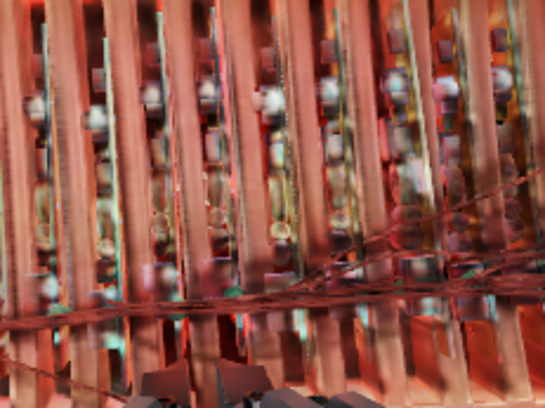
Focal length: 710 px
> From where this photo was taken, how far away is the point at column 206, row 156? Reply in plain English.
Somewhere near 22.2 centimeters.
> What's the distance from my viewpoint to the point at column 145, row 10? Reply in plain English.
22.6 centimeters or so.
> What's the camera's distance to the point at column 430, row 211? Reply in plain English.
Approximately 21.0 centimeters.
> Estimate the true distance between the point at column 145, row 10 and the point at column 395, row 345. Reply in plain English.
Roughly 12.9 centimeters in a straight line.
